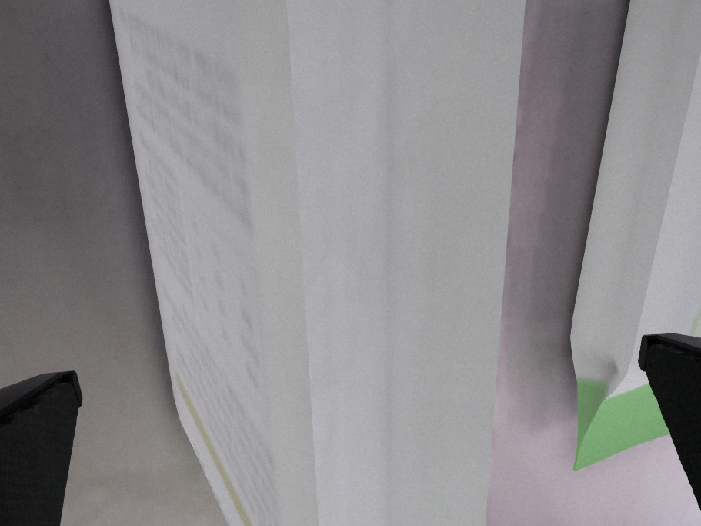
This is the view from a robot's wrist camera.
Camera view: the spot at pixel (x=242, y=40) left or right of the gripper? left
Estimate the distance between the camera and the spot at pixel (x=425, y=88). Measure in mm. 100
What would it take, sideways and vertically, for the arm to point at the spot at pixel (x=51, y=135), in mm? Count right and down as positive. [-73, -8]
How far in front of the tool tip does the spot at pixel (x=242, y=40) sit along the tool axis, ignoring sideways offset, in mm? 9
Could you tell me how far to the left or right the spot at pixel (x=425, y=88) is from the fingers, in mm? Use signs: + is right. 8
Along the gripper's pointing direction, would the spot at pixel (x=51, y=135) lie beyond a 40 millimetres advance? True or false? True
